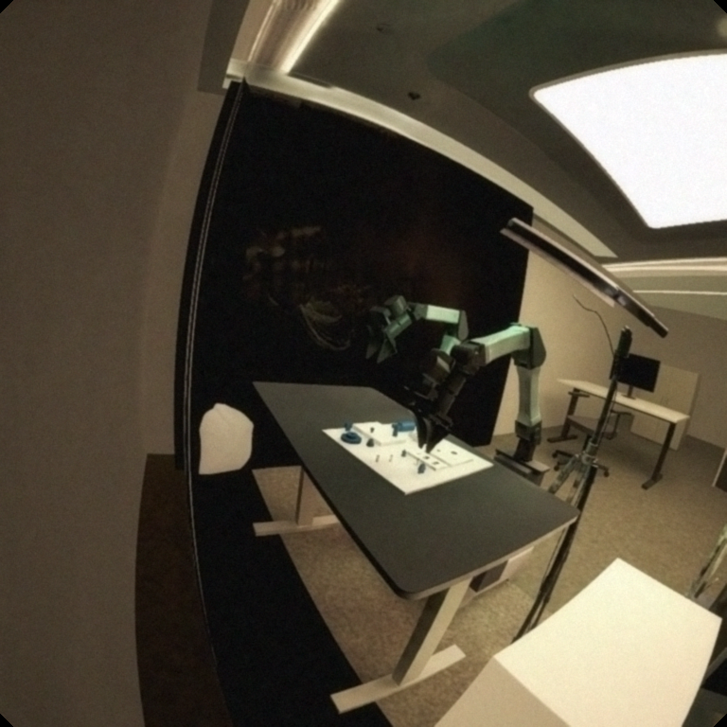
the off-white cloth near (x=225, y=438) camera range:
75.6 inches
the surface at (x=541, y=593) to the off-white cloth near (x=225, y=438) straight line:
70.0 inches
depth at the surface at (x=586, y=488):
31.1 inches
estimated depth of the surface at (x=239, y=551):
52.8 inches
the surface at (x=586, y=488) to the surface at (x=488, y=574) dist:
20.4 inches
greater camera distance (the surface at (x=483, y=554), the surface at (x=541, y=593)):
The surface at (x=541, y=593)
